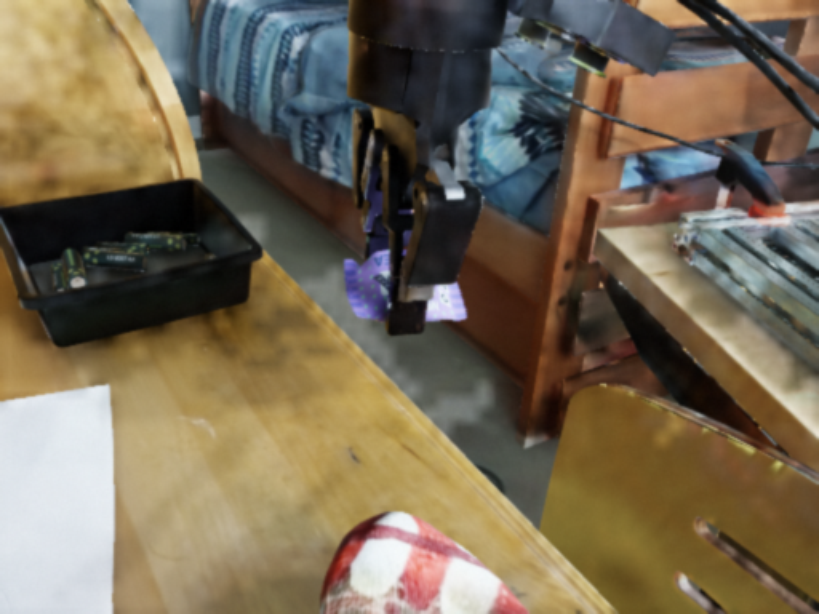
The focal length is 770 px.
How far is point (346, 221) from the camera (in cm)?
233.3
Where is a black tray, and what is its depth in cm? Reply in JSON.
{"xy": [187, 205], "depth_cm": 69.1}
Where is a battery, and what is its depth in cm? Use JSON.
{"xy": [163, 243], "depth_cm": 65.8}
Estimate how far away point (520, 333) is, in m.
1.716
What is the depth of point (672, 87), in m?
1.321
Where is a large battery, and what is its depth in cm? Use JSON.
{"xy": [91, 259], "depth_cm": 62.7}
